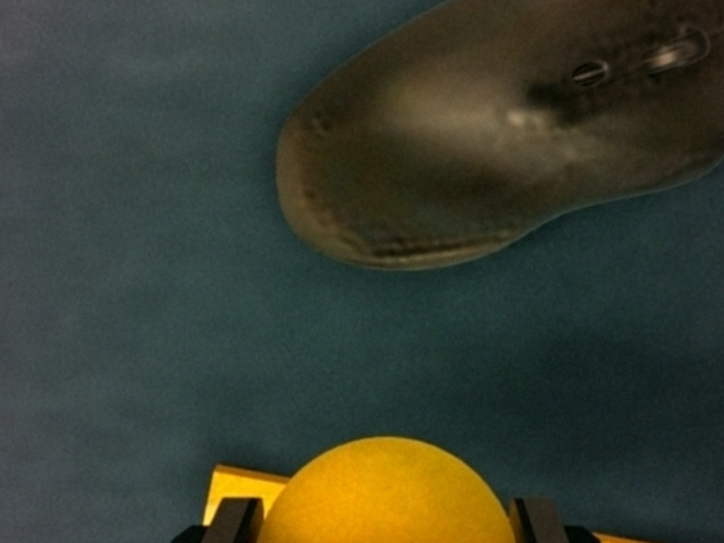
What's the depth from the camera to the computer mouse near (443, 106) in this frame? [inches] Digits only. 7.4
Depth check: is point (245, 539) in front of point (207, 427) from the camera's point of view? yes
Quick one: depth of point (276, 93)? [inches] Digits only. 8.8
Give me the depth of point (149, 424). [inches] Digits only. 9.5
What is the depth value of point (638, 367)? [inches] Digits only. 9.1
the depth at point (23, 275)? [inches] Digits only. 9.2
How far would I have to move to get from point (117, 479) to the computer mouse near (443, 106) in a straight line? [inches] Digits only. 5.4
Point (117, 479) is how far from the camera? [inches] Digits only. 9.6
